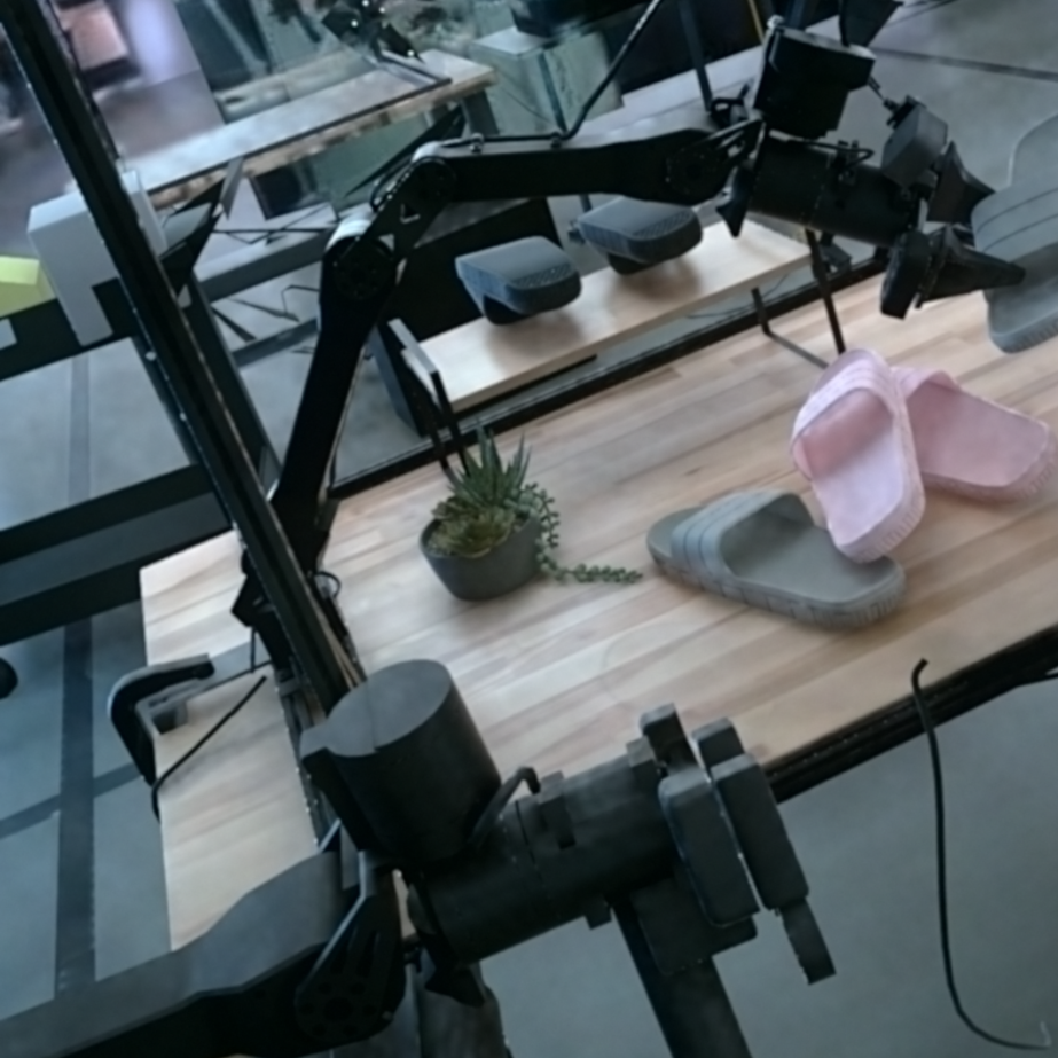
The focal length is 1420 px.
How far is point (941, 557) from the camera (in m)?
1.129
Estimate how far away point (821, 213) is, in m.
1.011
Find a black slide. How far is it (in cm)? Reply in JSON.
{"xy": [535, 264], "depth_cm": 139.6}
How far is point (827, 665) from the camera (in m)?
1.049
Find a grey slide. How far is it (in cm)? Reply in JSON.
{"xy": [1048, 232], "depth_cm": 98.6}
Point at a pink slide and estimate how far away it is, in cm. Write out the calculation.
Pixel: (883, 490)
Edge pixels: (810, 481), (911, 429)
Size in pixels = √((911 - 810)² + (481 - 429)²) = 114 px
Physical size ≈ 9.3 cm
Distance from the camera = focal length · physical size / size in pixels = 1420 · 9.3 / 114 = 115.8 cm
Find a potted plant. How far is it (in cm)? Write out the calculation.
Pixel: (469, 531)
Edge pixels: (459, 599), (530, 453)
Size in pixels = √((530 - 459)² + (599 - 453)²) = 162 px
Physical size ≈ 14.7 cm
Distance from the camera = focal length · physical size / size in pixels = 1420 · 14.7 / 162 = 128.9 cm
